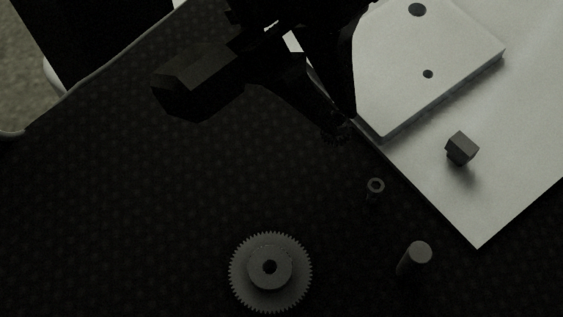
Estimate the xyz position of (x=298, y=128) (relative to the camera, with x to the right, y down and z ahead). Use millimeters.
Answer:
(15, -26, 469)

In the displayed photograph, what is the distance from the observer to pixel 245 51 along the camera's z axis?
0.312 metres

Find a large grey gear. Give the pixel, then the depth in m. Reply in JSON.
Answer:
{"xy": [295, 285], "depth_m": 0.396}

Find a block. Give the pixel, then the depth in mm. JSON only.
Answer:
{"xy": [461, 150], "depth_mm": 420}

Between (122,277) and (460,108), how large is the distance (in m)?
0.311

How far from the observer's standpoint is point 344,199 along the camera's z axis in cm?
43.7

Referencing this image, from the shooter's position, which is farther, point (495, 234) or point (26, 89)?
point (26, 89)

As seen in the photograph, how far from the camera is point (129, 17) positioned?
662mm

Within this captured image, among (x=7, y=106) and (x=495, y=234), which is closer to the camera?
(x=495, y=234)

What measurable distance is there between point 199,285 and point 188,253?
0.027m

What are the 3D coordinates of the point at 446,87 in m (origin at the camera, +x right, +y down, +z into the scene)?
(0.141, -0.060, 0.462)

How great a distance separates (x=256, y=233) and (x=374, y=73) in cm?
17.2

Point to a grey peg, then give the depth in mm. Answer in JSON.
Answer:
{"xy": [406, 268], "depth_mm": 382}

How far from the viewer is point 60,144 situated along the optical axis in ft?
1.511

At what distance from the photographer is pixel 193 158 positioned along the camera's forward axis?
45.6 cm

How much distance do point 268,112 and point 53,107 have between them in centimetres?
18.8

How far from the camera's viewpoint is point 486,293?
40.2cm

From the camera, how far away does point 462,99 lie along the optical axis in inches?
18.61

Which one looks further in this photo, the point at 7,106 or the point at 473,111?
the point at 7,106

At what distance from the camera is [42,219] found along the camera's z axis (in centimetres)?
43.2
